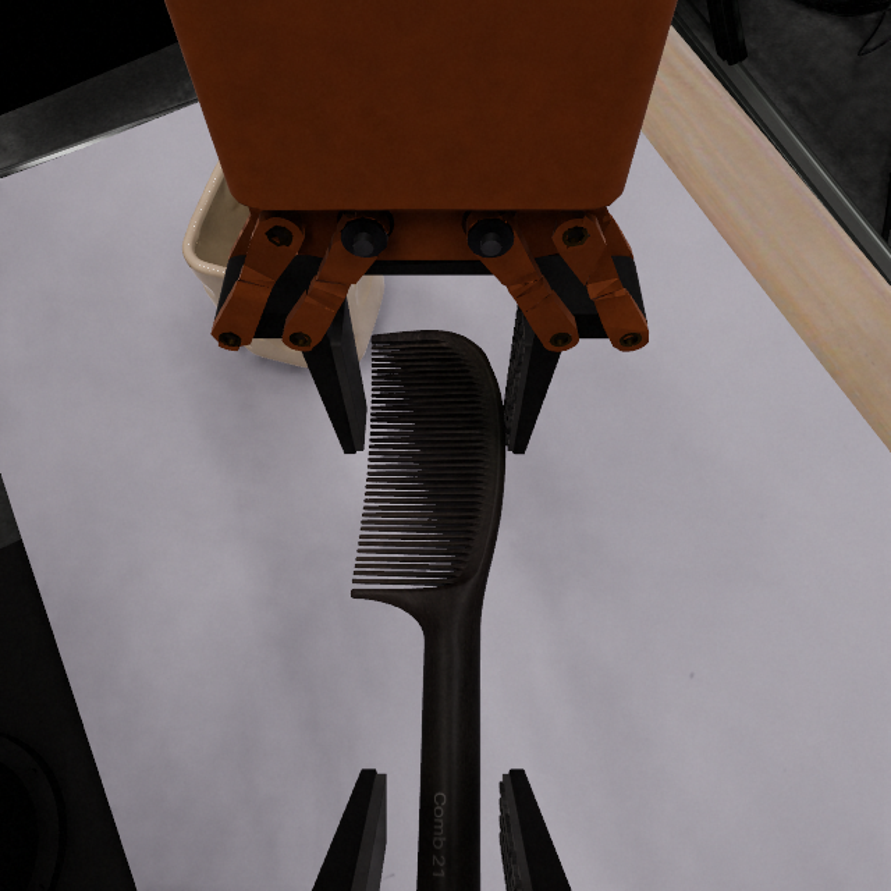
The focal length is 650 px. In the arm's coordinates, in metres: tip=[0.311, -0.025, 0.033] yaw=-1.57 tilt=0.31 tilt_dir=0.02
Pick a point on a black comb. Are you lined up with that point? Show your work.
Black comb: pixel (472, 482)
Going straight down, the gripper lands at: (442, 804)
Offset right in the image: about 0.010 m
Offset up in the image: about 0.101 m
Image right, in the arm's axes = (cos(yaw), sin(yaw)) = (cos(-1.57), sin(-1.57)) = (0.001, -1.000)
Image up, in the arm's axes = (-sin(yaw), cos(yaw)) = (1.000, 0.001)
Move = offset right * image right + offset up * image up = 0.010 * (0.001, -1.000) + 0.101 * (1.000, 0.001) = (0.101, -0.010) m
Goal = tip + move = (0.311, -0.025) + (0.101, -0.010) = (0.412, -0.035) m
Length of the move = sqrt(0.101^2 + (-0.010)^2) = 0.101 m
Lined up (within 0.02 m)? 0.101 >= 0.02, so no
